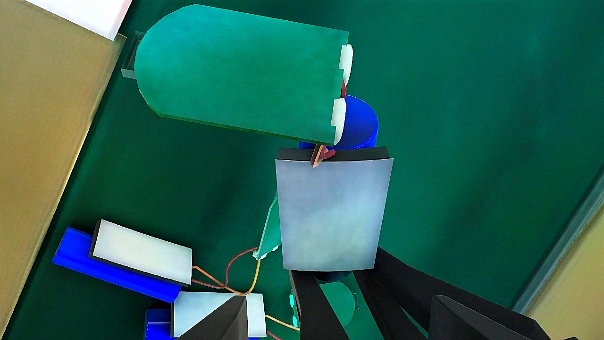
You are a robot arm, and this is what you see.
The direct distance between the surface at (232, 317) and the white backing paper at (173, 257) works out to 213 mm.
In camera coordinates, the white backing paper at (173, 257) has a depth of 306 mm.
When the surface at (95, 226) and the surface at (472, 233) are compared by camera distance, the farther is the surface at (472, 233).
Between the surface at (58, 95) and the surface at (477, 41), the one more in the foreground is the surface at (58, 95).
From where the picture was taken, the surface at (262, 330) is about 326 mm away.
